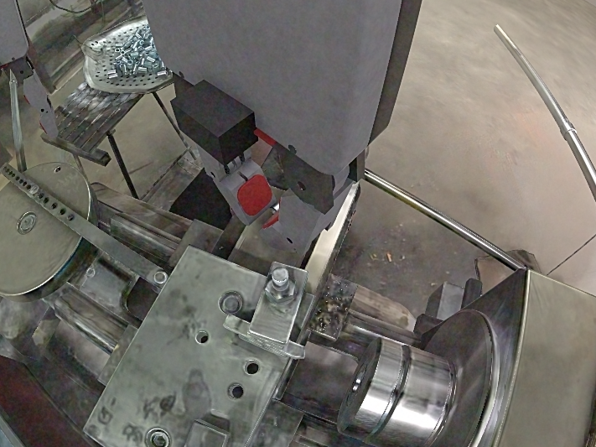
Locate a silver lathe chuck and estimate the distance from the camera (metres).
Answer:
(390,387), 0.182 metres

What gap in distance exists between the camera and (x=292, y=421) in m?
0.262

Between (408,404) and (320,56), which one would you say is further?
(408,404)

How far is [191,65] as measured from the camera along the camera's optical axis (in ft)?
0.563

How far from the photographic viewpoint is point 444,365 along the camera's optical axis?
19.6 cm

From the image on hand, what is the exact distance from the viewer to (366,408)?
7.03 inches

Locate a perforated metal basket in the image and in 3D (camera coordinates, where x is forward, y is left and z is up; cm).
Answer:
(158, 85), at (68.5, 30.4, 30.3)

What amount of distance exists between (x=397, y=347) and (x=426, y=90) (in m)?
1.858

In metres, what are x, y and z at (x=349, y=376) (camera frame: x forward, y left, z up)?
(0.403, -0.066, -0.189)

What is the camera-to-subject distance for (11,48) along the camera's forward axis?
1.120ft

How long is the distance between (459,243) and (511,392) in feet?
4.198

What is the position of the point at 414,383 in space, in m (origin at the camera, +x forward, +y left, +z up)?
(0.182, -0.069, -0.093)

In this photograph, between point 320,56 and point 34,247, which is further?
point 34,247

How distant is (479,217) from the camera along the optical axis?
1.360 meters

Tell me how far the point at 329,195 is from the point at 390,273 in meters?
1.116

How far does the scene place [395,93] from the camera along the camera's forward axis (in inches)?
5.49

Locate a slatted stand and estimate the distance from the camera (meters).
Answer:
(84, 125), 0.644 meters

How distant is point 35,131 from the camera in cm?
155.7

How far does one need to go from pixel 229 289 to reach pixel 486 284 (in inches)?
48.99

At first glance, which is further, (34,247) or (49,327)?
(49,327)

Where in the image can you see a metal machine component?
[209, 308]
